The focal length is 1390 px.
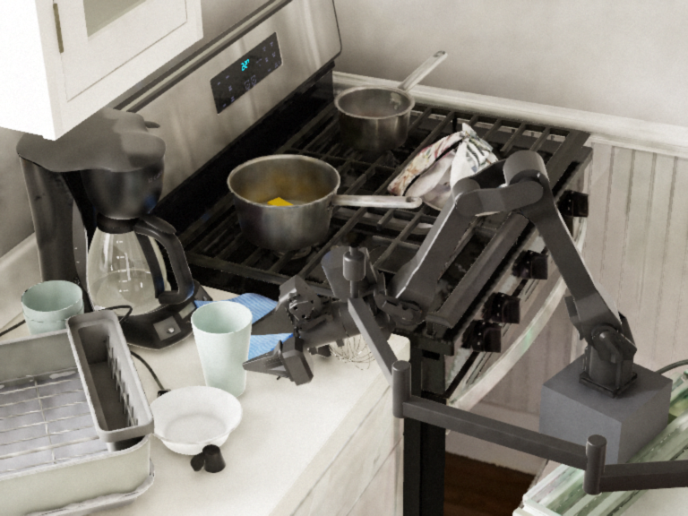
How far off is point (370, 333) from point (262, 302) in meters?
0.61

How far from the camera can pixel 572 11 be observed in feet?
9.03

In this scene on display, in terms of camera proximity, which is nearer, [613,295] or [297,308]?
[297,308]

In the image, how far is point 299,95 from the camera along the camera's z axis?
281.3 centimetres

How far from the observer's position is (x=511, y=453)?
2.73 meters

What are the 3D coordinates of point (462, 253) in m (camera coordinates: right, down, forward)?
(0.211, -0.009, 2.474)

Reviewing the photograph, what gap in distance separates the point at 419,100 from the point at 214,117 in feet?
2.06

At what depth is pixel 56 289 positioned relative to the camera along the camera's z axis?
82.07 inches

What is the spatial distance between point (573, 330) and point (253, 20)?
1.03 metres

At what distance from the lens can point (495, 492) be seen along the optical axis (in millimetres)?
2677

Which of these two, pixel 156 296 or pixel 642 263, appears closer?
pixel 156 296

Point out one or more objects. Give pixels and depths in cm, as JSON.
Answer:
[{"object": "small steel pot", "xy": [386, 111], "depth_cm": 277.0}, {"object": "light green cup", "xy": [223, 359], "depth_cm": 200.9}, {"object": "grate", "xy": [558, 159], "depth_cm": 263.4}, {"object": "patterned cloth", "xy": [468, 164], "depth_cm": 246.3}]

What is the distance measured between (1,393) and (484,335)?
2.588 ft

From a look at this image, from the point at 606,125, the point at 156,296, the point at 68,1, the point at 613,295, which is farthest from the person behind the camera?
the point at 613,295

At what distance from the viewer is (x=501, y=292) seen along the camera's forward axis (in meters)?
2.43

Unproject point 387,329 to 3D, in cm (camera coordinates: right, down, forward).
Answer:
(6.3, 10.3, 201.1)

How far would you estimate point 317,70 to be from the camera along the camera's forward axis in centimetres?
282.3

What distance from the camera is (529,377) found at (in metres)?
2.74
